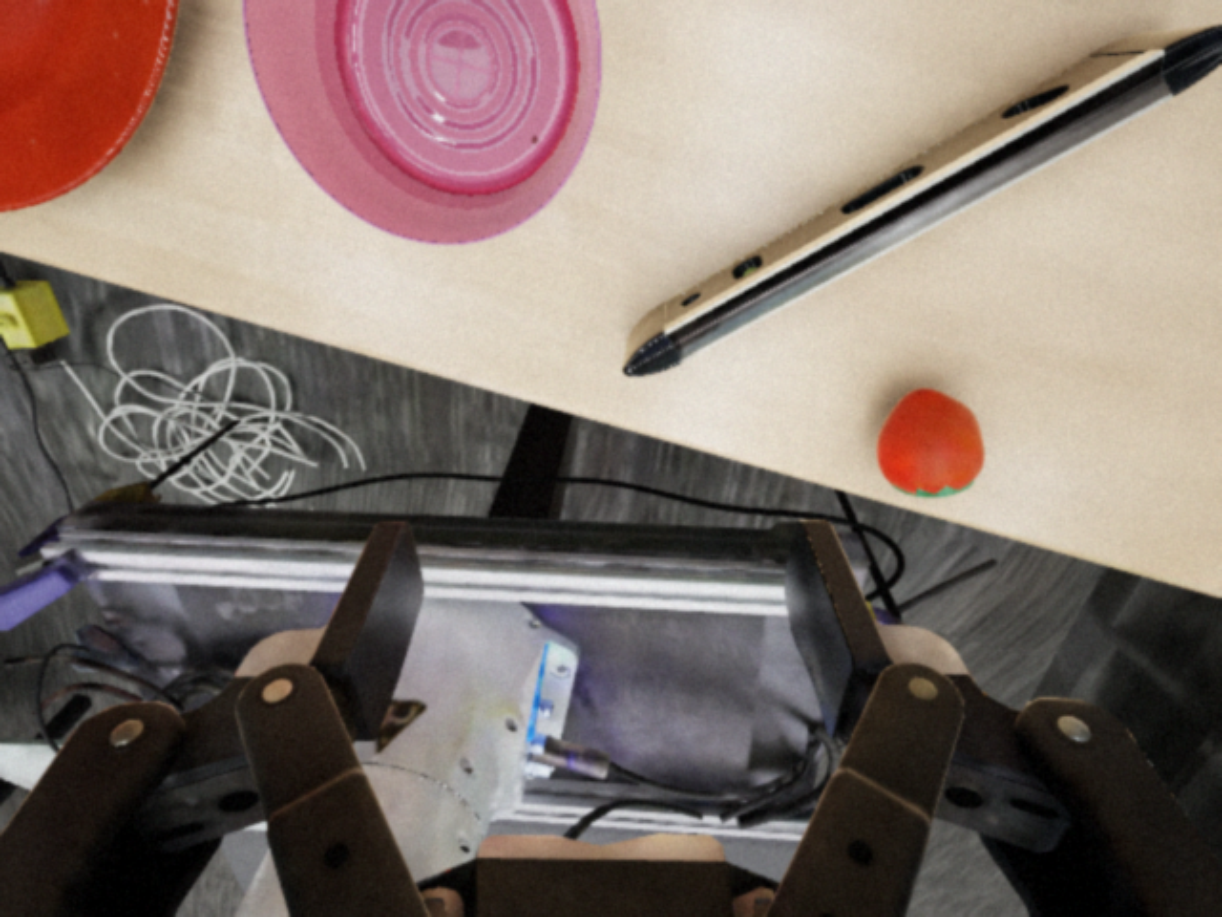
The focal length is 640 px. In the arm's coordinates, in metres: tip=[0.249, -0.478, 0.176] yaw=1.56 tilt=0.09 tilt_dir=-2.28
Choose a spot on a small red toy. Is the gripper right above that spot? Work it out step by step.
Small red toy: at (930, 436)
Where the gripper would land: (635, 305)
Error right in the picture: about 0.127 m
Error up in the picture: about -0.042 m
Picture right, in the arm's axes = (cos(yaw), sin(yaw)) = (cos(1.56), sin(1.56)) = (0.011, 1.000)
Picture up, in the arm's axes = (-sin(yaw), cos(yaw)) = (-1.000, 0.011)
Move = error right * picture right + error up * picture up = 0.127 * (0.011, 1.000) + (-0.042) * (-1.000, 0.011) = (0.043, 0.127) m
New position = tip + move = (0.249, -0.478) + (0.043, 0.127) = (0.292, -0.351) m
Distance to move = sqrt(0.043^2 + 0.127^2) = 0.134 m
Lined up (within 0.02 m)? 0.134 >= 0.02, so no
